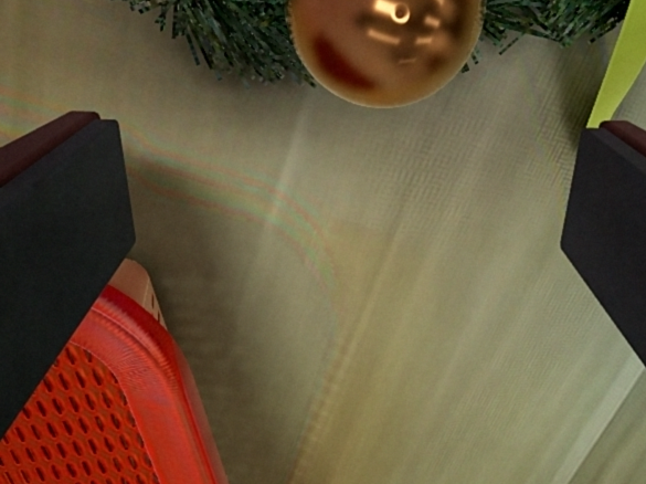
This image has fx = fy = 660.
Could you tell me how far to the left or right the red plastic basket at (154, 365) is from the fingers, in centimeters? Roughly is fine. Reply in plain English.
Answer:
It's 5 centimeters to the left.
What's the approach-axis offset to point (311, 480) from the fingertips, in centimeters? Roughly is fine. Reply in plain English.
Answer:
Approx. 13 centimeters.
Is point (309, 119) within 3.9 centimeters of the gripper's line of approach?
Answer:
Yes
how to center the jaws on point (311, 480)? left or right, up or down, how much
Answer in centimeters. Roughly is fine. Reply in plain English.
Answer:
2 centimeters to the left and 20 centimeters down to line up with point (311, 480).
What is the remaining forward travel for the fingers to reach point (309, 119), in centimeters? Roughly is fine. Reply in plain English.
Answer:
13 centimeters in the pointing direction.
